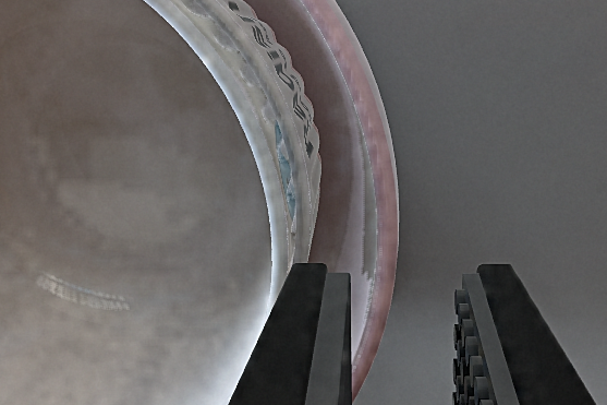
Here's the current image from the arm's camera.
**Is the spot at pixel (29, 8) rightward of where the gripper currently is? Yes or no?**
No.

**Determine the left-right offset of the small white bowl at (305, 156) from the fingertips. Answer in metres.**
Left 0.017 m.

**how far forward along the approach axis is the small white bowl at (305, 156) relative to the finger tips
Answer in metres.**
0.057 m.

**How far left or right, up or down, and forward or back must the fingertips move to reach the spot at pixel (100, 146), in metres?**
Left 0.075 m, then up 0.000 m, then forward 0.103 m.

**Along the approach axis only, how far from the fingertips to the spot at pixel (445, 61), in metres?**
0.123 m.

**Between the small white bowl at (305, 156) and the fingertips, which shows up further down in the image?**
The fingertips.

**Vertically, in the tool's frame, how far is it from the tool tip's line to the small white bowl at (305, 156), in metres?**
Up 0.010 m.

